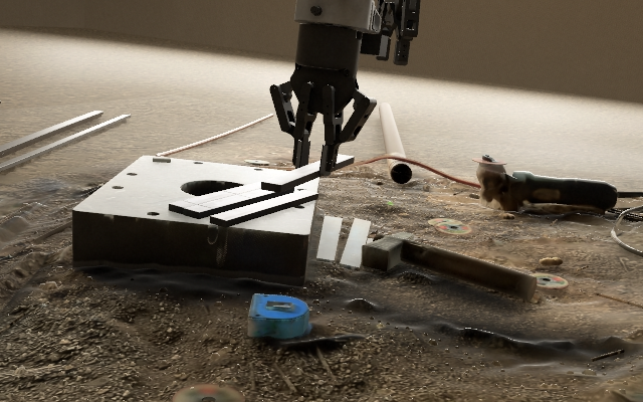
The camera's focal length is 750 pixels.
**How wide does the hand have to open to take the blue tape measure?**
I'd put it at 6.4cm.

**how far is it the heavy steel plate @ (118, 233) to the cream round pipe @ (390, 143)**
Roughly 107.6cm in a straight line.

